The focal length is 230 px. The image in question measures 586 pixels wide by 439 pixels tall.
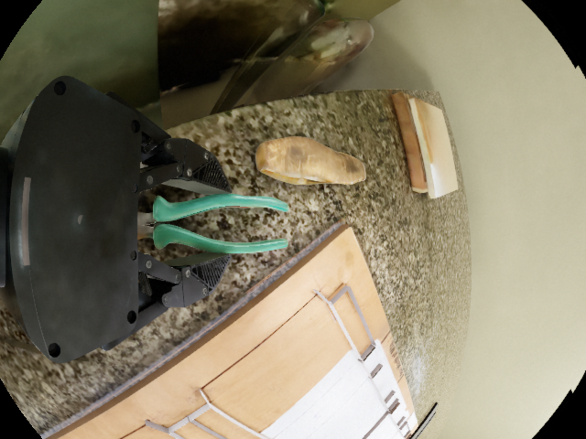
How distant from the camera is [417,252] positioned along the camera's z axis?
0.409 metres

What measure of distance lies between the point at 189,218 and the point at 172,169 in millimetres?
94

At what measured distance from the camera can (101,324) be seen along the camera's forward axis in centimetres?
4.8

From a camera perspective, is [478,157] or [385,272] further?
[478,157]

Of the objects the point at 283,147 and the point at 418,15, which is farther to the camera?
the point at 418,15

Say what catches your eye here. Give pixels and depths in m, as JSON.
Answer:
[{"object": "brown lumpy block", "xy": [326, 162], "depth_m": 0.238}, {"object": "green handled pliers", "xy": [160, 212], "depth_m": 0.159}]

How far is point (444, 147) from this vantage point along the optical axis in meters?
0.428

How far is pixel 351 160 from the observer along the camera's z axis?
271mm

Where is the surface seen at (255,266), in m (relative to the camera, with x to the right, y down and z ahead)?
(-0.039, 0.048, 0.230)

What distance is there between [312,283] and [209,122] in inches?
8.01

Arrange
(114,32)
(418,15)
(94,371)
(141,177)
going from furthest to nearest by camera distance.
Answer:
(418,15), (114,32), (94,371), (141,177)

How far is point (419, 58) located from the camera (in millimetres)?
626

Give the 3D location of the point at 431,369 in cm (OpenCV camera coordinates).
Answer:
(44.1, 47.9, 52.6)

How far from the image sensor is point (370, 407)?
1.076ft

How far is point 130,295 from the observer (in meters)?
0.064

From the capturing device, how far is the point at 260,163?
21.3cm

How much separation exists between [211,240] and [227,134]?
0.107 m

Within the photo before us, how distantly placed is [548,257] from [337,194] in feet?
3.066
